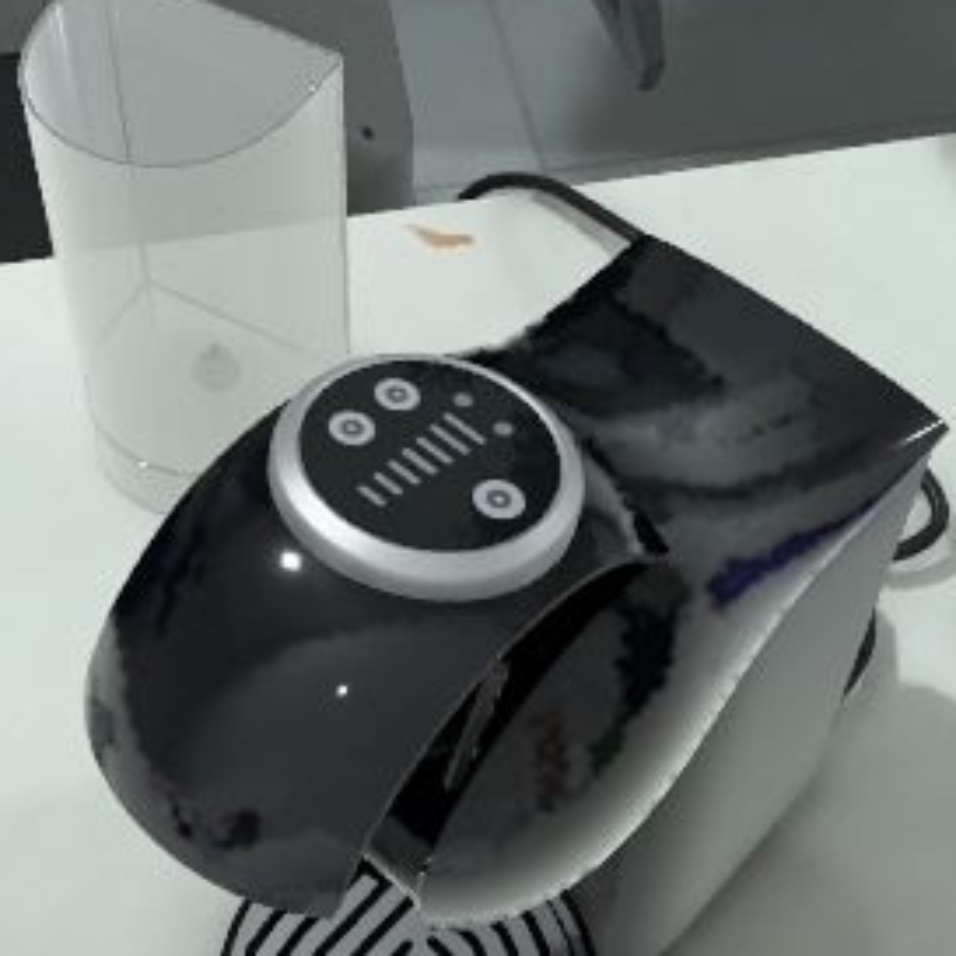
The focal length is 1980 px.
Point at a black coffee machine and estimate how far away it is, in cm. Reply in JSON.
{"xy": [558, 572], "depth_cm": 35.7}
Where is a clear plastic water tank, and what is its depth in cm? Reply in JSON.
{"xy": [159, 190], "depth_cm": 55.5}
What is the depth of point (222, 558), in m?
0.355
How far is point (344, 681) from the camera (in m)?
0.342
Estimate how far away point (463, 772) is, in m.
0.386
